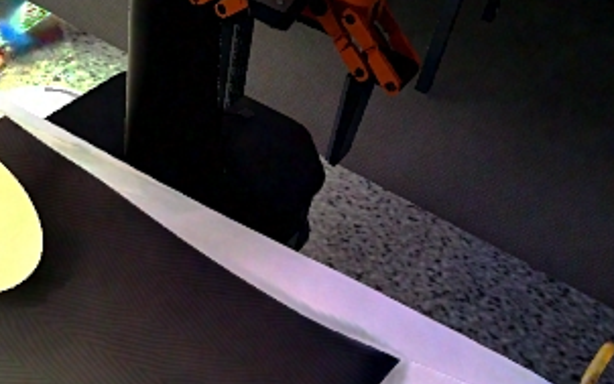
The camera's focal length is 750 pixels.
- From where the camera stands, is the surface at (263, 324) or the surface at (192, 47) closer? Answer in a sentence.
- The closer one is the surface at (263, 324).
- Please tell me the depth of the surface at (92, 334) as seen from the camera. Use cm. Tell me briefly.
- Approximately 60.1 cm.
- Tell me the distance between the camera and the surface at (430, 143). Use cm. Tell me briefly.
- Roughly 213.3 cm.
